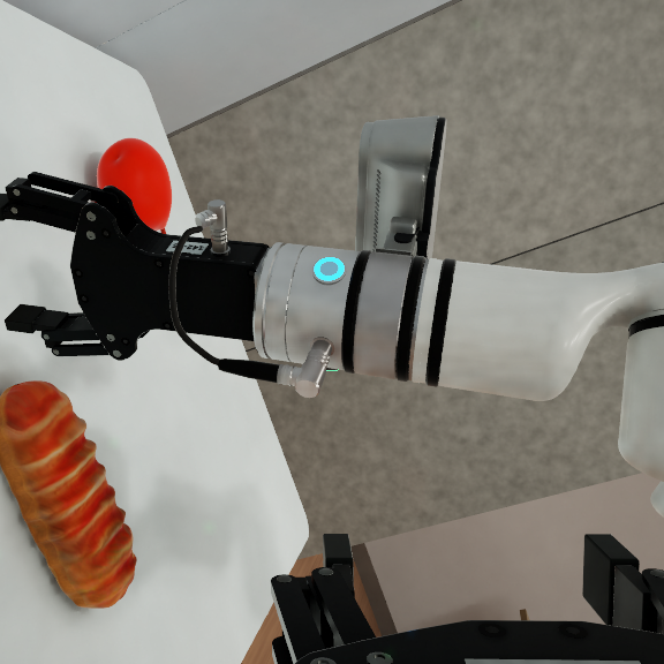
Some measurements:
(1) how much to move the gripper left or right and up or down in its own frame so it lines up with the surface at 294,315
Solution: Left 46 mm; up 54 mm
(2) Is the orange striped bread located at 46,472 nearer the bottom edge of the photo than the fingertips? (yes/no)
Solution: No
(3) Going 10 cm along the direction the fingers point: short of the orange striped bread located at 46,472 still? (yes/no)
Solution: Yes
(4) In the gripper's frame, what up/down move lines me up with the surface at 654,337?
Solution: Up 48 mm
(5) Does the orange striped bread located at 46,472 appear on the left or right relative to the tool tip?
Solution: Left
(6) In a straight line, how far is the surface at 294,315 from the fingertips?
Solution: ~150 mm
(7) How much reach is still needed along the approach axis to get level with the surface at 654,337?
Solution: ~112 mm
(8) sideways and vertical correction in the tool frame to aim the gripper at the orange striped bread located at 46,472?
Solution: Left 187 mm; down 45 mm
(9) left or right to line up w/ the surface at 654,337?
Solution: Right
